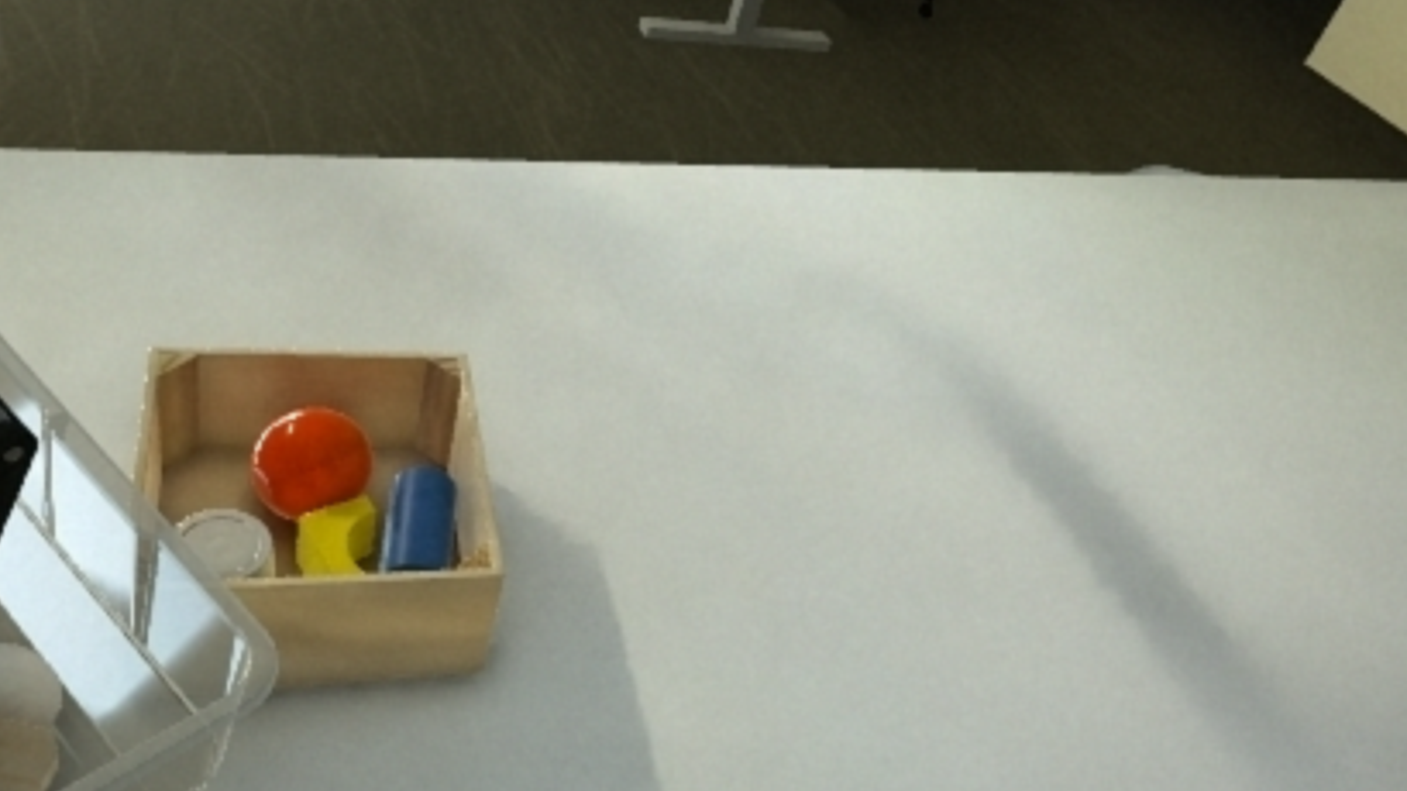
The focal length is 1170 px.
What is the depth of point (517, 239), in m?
0.732
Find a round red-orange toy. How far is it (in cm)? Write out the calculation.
Pixel: (314, 455)
Endpoints: (251, 479), (367, 440)
Size in pixels = sqrt((367 - 251)**2 + (479 - 440)**2) = 122 px
Physical size ~ 4.9 cm
Distance = focal length * physical size / size in pixels = 1170 * 4.9 / 122 = 47.0 cm
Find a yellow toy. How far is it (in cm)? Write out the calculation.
Pixel: (331, 548)
Endpoints: (299, 539), (374, 534)
Size in pixels = sqrt((374 - 299)**2 + (539 - 534)**2) = 75 px
Physical size ~ 3.2 cm
Distance = focal length * physical size / size in pixels = 1170 * 3.2 / 75 = 49.9 cm
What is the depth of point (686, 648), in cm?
52.2
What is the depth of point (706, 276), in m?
0.756
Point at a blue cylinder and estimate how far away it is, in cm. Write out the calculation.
Pixel: (417, 503)
Endpoints: (385, 519), (454, 524)
Size in pixels = sqrt((454 - 385)**2 + (524 - 519)**2) = 69 px
Physical size ~ 2.9 cm
Distance = focal length * physical size / size in pixels = 1170 * 2.9 / 69 = 49.2 cm
